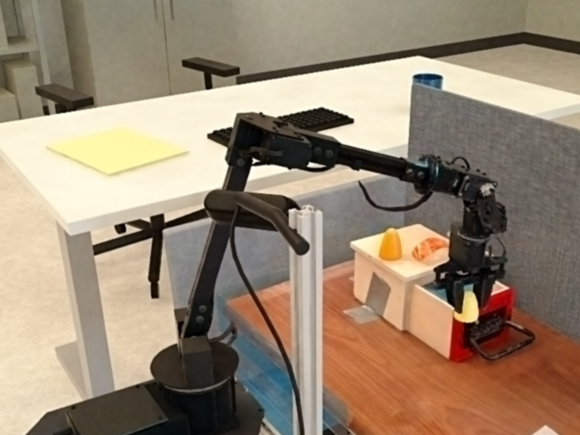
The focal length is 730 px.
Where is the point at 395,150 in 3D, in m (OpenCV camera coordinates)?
(0.247, -0.156, 1.718)

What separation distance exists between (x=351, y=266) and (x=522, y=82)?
1.22 meters

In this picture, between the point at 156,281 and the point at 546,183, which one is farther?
the point at 156,281

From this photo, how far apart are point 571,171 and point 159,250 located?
5.966 ft

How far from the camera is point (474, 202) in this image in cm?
89.2

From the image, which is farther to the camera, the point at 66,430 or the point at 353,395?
the point at 353,395

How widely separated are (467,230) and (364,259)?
0.28m

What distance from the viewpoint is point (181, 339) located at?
831 mm

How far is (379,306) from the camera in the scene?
1.16 metres

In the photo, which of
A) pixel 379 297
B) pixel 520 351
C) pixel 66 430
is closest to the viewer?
pixel 66 430

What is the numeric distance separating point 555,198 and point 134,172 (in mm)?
889

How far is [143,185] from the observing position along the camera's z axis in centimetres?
150.8

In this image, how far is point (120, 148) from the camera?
1.71 meters

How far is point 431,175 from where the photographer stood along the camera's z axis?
0.84 metres

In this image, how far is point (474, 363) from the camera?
1.04 m

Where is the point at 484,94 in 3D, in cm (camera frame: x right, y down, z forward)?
(56.4, -35.7, 213.4)

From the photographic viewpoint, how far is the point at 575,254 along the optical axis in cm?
106.2
